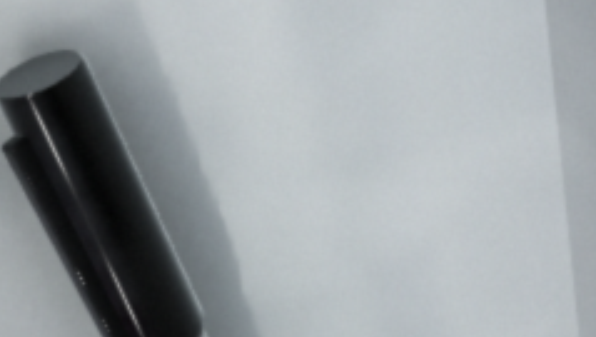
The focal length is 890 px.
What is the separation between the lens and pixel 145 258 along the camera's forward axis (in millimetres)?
117

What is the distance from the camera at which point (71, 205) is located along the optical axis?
110mm

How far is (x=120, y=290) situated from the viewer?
0.386ft

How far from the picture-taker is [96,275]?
0.382 ft

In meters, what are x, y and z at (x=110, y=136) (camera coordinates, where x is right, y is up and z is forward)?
(-0.023, 0.004, 0.110)

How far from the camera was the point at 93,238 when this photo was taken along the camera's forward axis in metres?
0.113

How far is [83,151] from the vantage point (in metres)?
0.107

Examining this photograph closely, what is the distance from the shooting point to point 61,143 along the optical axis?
0.346 ft

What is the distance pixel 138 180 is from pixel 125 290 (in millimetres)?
15

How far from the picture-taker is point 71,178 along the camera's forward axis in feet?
0.355

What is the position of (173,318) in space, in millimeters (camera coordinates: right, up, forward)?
(-17, -21, 123)

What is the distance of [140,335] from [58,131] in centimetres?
3.3

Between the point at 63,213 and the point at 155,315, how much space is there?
0.80 inches

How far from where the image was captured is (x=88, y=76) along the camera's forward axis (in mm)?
107

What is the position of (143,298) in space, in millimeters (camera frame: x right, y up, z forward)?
(-21, -17, 119)

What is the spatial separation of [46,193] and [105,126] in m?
0.011
